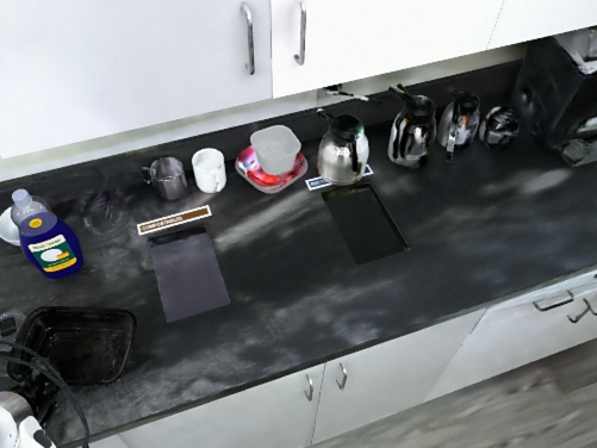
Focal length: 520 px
I'm wondering how far the blue dish soap bottle located at (x=54, y=246) is from the point at (x=36, y=88).
0.5 meters
Camera-wise, the blue dish soap bottle located at (x=54, y=246) or the steel coffee pot located at (x=464, y=123), which is closer?
the blue dish soap bottle
How far is the point at (x=567, y=104) from me, looking through this camera?
1.3 meters
How far off is the point at (x=279, y=292) from the shiny rounded container located at (x=507, y=125)?
0.8 meters
